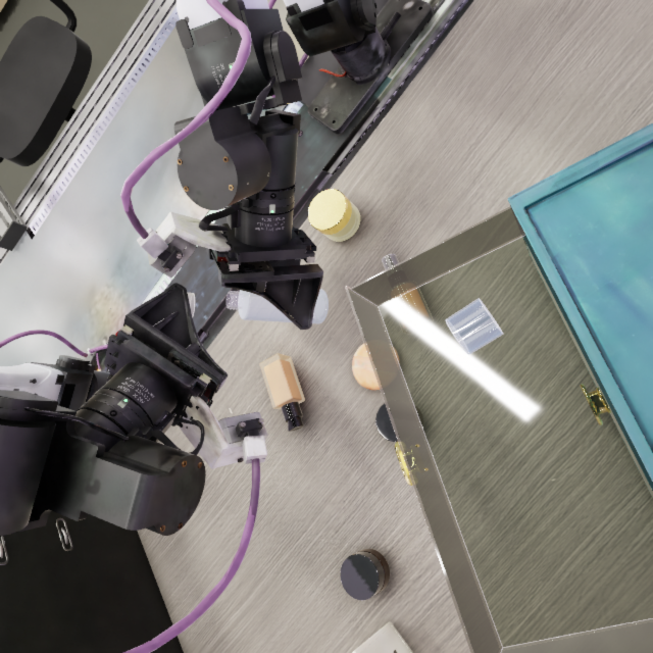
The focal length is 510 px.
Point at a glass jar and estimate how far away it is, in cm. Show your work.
Location: (355, 225)
Edges: (333, 240), (358, 210)
Size in the image = sqrt((358 - 333)^2 + (240 - 210)^2) = 39 px
Physical size ≈ 5.0 cm
Distance = focal length * physical size / size in the image = 510 * 5.0 / 39 = 65.4 cm
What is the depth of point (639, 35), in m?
0.547
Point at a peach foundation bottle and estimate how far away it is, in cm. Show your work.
Location: (281, 366)
Edges: (273, 356), (288, 402)
Size in the image = sqrt((288 - 273)^2 + (402 - 356)^2) = 48 px
Physical size ≈ 6.3 cm
Distance = focal length * physical size / size in the image = 510 * 6.3 / 48 = 66.9 cm
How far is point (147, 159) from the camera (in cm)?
37.2
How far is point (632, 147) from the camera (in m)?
0.375
